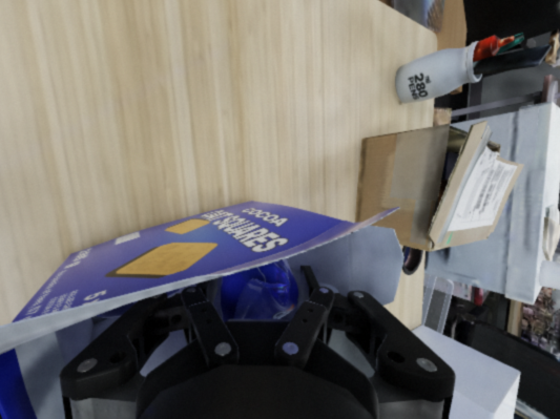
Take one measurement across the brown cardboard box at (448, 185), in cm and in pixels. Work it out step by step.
Physical size ≈ 27.7 cm
Edges: (356, 201), (520, 173)
Size in the image = √((520 - 356)² + (201 - 173)²) = 166 px
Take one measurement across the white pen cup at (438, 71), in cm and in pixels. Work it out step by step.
Physical size ≈ 6.6 cm
Edges: (433, 52), (445, 94)
Size in the image = √((445 - 433)² + (94 - 52)²) = 44 px
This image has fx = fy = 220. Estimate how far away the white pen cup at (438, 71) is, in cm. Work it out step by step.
Distance = focal length · physical size / size in the image = 220 · 6.6 / 44 = 33.0 cm
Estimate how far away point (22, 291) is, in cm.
17.1
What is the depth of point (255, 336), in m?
0.099
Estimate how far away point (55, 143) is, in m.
0.172
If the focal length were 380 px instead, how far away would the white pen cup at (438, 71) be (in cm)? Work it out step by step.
Distance = focal length · physical size / size in the image = 380 · 6.6 / 44 = 57.0 cm
